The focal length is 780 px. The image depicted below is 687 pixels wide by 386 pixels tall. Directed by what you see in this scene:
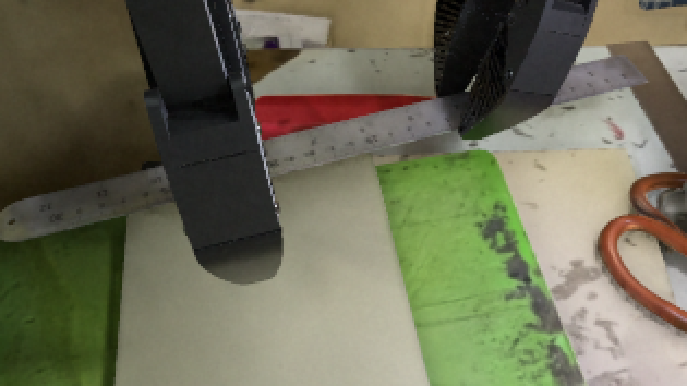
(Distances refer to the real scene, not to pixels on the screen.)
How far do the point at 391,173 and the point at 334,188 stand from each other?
0.035 meters

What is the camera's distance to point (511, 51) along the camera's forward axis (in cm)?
33.4

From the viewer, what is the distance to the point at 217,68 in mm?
207

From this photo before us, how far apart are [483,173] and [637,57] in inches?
7.13

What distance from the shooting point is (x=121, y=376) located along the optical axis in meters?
0.341

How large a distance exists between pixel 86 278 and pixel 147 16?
0.757 ft

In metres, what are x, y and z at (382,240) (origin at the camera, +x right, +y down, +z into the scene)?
(0.019, 0.023, 0.378)

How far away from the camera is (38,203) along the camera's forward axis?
374 millimetres

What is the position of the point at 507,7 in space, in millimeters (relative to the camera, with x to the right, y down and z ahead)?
(81, -92, 378)

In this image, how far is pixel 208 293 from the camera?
0.367 m

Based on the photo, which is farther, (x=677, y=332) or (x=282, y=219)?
(x=282, y=219)

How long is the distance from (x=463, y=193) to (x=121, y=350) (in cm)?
18.2

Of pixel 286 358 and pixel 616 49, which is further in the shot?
pixel 616 49

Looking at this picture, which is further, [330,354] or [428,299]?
[428,299]

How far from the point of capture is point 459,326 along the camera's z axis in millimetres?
351

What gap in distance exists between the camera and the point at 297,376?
0.332 m

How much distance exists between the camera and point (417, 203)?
0.404 metres
